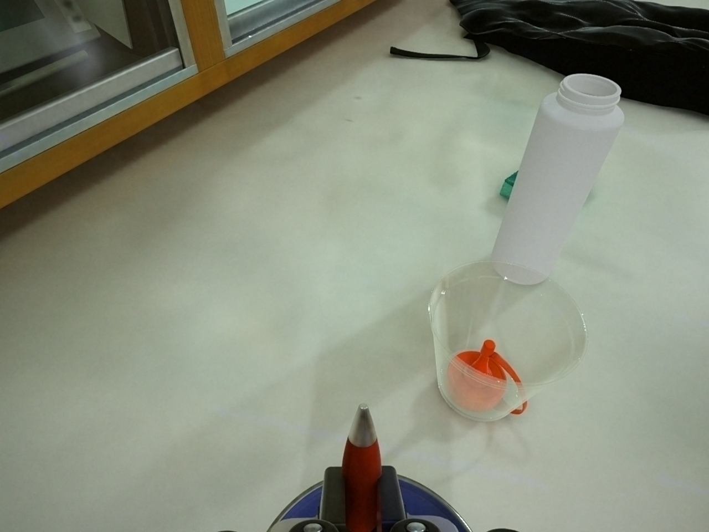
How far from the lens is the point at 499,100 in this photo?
2.069ft

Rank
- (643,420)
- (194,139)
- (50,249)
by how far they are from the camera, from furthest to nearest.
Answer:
(194,139)
(50,249)
(643,420)

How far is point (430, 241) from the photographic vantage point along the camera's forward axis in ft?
1.41

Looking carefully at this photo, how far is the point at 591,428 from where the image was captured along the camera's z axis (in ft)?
1.00

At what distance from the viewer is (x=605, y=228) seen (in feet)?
1.46

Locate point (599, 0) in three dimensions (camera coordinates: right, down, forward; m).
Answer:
(0.426, -0.463, 0.784)

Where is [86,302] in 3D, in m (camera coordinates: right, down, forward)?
(-0.222, 0.030, 0.373)

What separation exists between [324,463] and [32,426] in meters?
0.20

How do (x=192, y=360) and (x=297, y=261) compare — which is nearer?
(x=192, y=360)

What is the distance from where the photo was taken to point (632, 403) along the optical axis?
0.32m

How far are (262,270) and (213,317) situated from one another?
6.1 centimetres

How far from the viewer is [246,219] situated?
447mm

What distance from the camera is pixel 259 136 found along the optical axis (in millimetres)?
556

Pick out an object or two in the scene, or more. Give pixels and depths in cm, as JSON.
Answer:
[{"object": "clear plastic cup", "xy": [474, 295], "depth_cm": 31.2}, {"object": "white bottle", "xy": [558, 198], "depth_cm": 32.2}]

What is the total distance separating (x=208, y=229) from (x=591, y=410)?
1.172 feet

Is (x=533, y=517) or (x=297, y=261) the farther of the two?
(x=297, y=261)

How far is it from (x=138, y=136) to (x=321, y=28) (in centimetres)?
27.3

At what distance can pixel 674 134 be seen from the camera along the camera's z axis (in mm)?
573
